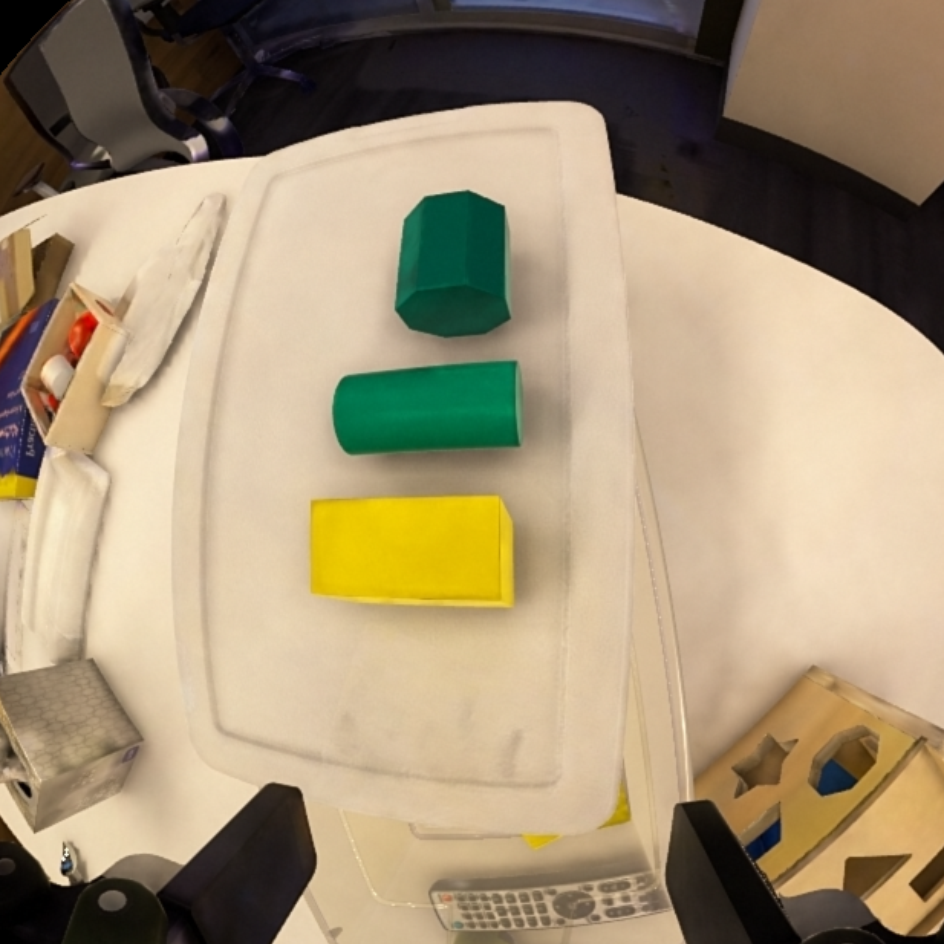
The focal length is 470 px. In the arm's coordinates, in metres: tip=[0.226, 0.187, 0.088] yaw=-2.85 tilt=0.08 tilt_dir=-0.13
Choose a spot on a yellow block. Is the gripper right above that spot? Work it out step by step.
Yellow block: at (410, 563)
Going straight down, the gripper lands at: (527, 698)
Gap right in the image: about -0.030 m
Gap up in the image: about 0.049 m
Image right, in the arm's axes = (cos(yaw), sin(yaw)) = (cos(-2.85), sin(-2.85)) = (-0.958, -0.287)
Image up, in the arm's axes = (-sin(yaw), cos(yaw)) = (0.287, -0.958)
Move = gap right * image right + gap up * image up = -0.030 * (-0.958, -0.287) + 0.049 * (0.287, -0.958) = (0.043, -0.038) m
New position = tip + move = (0.226, 0.187) + (0.043, -0.038) = (0.269, 0.149) m
Distance to move = sqrt(0.043^2 + (-0.038)^2) = 0.057 m
Lined up (within 0.02 m)? 0.057 >= 0.02, so no
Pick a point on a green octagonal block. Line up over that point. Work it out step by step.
Green octagonal block: at (439, 262)
Going straight down, the gripper lands at: (527, 698)
Gap right in the image: about -0.025 m
Gap up in the image: about 0.140 m
Image right, in the arm's axes = (cos(yaw), sin(yaw)) = (cos(-2.85), sin(-2.85)) = (-0.958, -0.287)
Image up, in the arm's axes = (-sin(yaw), cos(yaw)) = (0.287, -0.958)
Move = gap right * image right + gap up * image up = -0.025 * (-0.958, -0.287) + 0.140 * (0.287, -0.958) = (0.064, -0.127) m
New position = tip + move = (0.226, 0.187) + (0.064, -0.127) = (0.290, 0.060) m
Distance to move = sqrt(0.064^2 + (-0.127)^2) = 0.142 m
Lined up before the move (within 0.02 m)? 0.142 >= 0.02, so no
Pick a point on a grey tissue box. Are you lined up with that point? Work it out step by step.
Grey tissue box: at (48, 725)
Going straight down, the gripper lands at: (527, 698)
Gap right in the image: about -0.410 m
Gap up in the image: about -0.117 m
Image right, in the arm's axes = (cos(yaw), sin(yaw)) = (cos(-2.85), sin(-2.85)) = (-0.958, -0.287)
Image up, in the arm's axes = (-sin(yaw), cos(yaw)) = (0.287, -0.958)
Move = gap right * image right + gap up * image up = -0.410 * (-0.958, -0.287) + (-0.117) * (0.287, -0.958) = (0.359, 0.230) m
New position = tip + move = (0.226, 0.187) + (0.359, 0.230) = (0.585, 0.417) m
Distance to move = sqrt(0.359^2 + 0.230^2) = 0.426 m
Lined up (within 0.02 m)? 0.426 >= 0.02, so no
